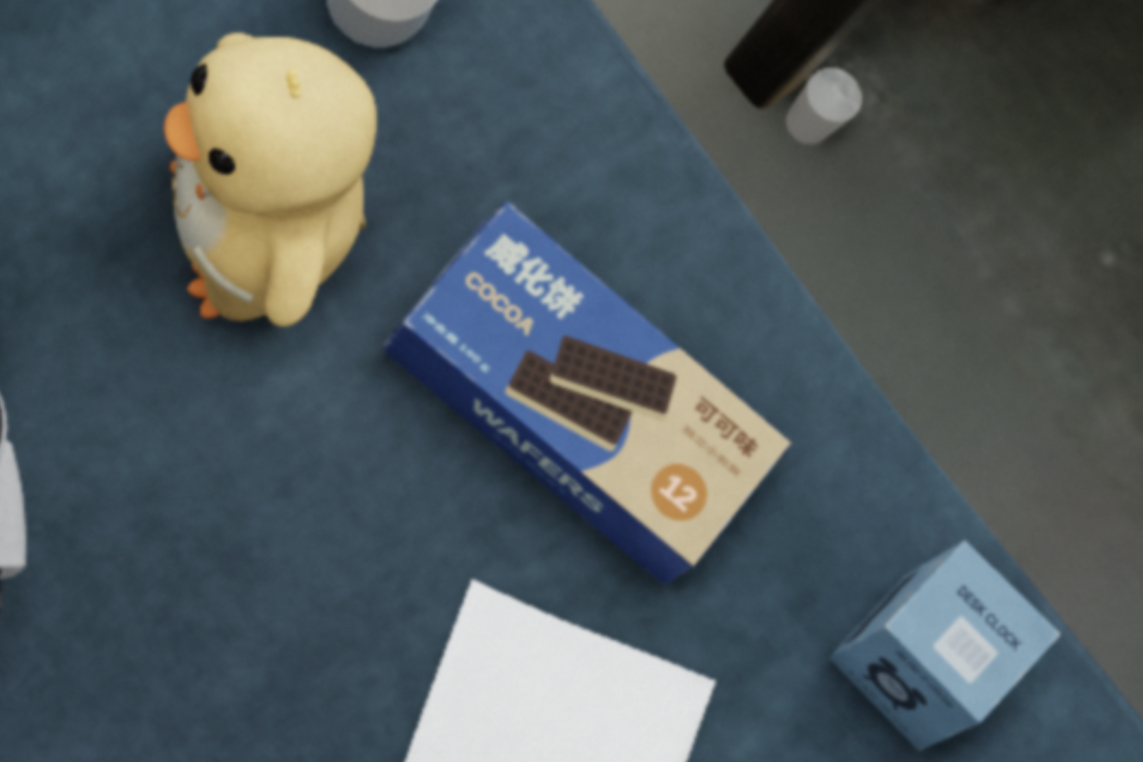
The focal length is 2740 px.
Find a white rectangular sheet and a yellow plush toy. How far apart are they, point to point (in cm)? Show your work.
White rectangular sheet: at (584, 756), depth ≈ 149.8 cm
Yellow plush toy: at (301, 149), depth ≈ 137.0 cm
Offset across the image ≈ 35.7 cm
Depth offset = 149.8 - 137.0 = 12.8 cm
Straight-line distance = sqrt(offset across the image^2 + depth offset^2) = sqrt(35.7^2 + 12.8^2) = 37.9 cm
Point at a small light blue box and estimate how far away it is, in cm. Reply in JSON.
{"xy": [950, 608], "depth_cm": 148.1}
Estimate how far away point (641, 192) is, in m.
1.613
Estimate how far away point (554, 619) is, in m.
1.518
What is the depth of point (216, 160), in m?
1.379
